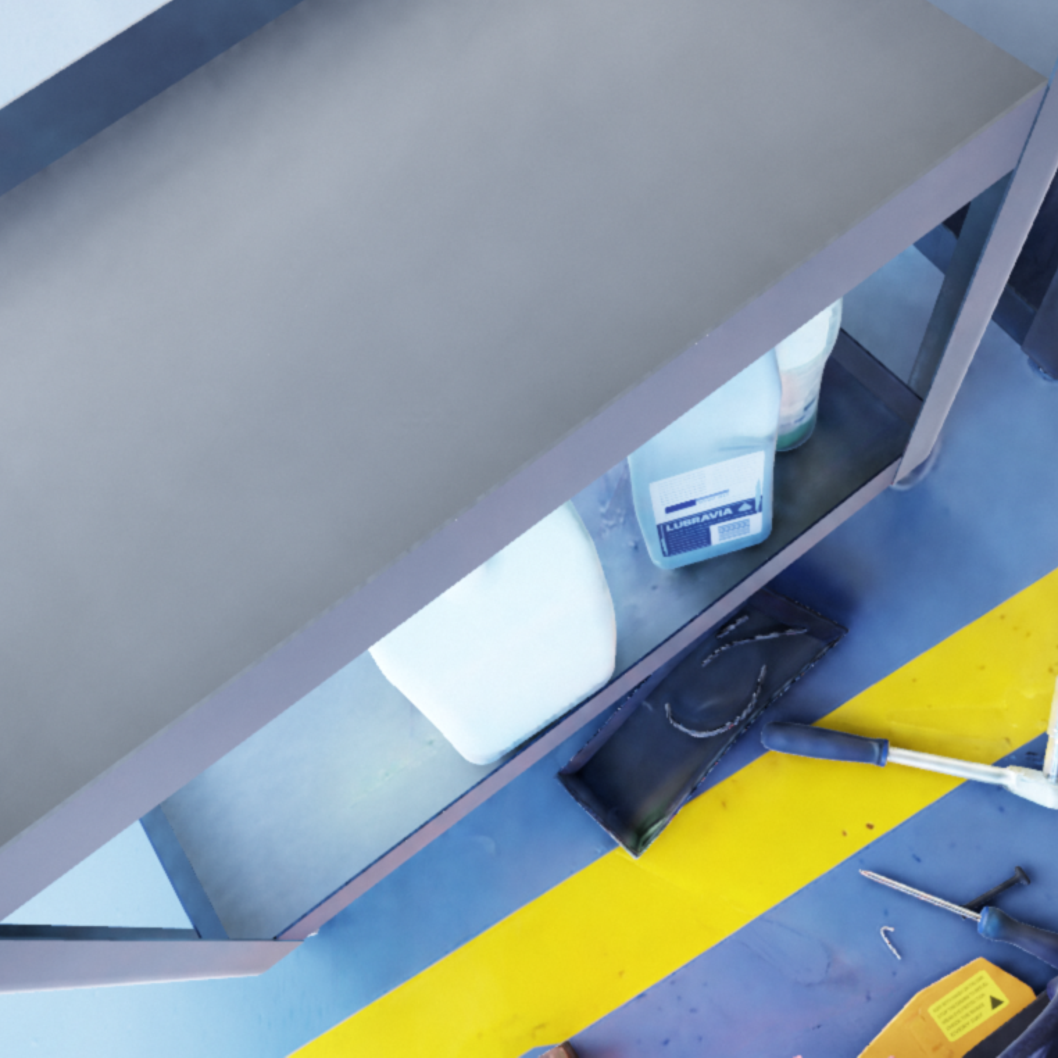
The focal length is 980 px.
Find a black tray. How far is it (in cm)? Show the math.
Position in the image: (675, 751)
Edge pixels: (594, 818), (799, 603)
Size in pixels = √((799 - 594)² + (818 - 603)²) = 297 px
Actual size ≈ 25.7 cm
Distance = focal length × actual size / size in pixels = 980 × 25.7 / 297 = 84.8 cm
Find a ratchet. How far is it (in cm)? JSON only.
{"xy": [1050, 794], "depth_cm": 76.0}
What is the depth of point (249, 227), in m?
0.57
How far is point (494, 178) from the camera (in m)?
0.55
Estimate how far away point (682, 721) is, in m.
0.86
